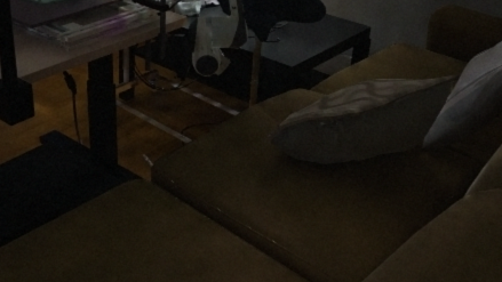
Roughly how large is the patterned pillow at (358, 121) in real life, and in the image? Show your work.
Real size ≈ 43.5 cm
Endpoints: (264, 142), (445, 102)
Size in pixels = √((445 − 264)² + (142 − 102)²) = 185 px
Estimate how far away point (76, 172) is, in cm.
202.3
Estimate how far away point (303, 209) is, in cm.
134.7
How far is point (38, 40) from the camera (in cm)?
151.2
